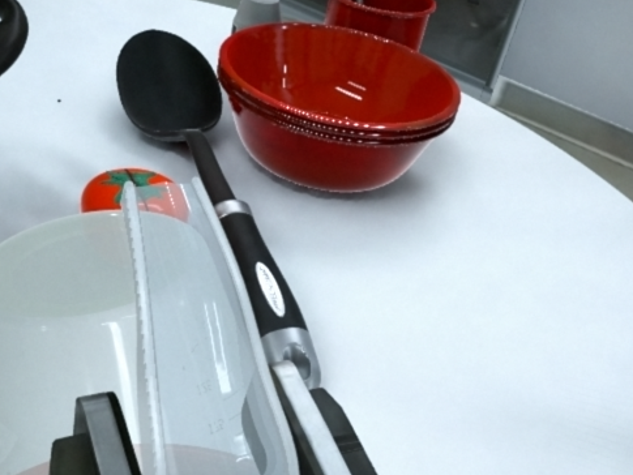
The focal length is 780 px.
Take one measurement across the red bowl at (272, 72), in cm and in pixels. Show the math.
Real size ~ 15.9 cm
Opposite edges: (220, 47), (457, 107)
Size in pixels = sqrt((457 - 220)**2 + (107 - 47)**2) = 244 px
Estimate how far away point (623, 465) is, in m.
0.365
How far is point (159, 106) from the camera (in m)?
0.565
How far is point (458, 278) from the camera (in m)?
0.465
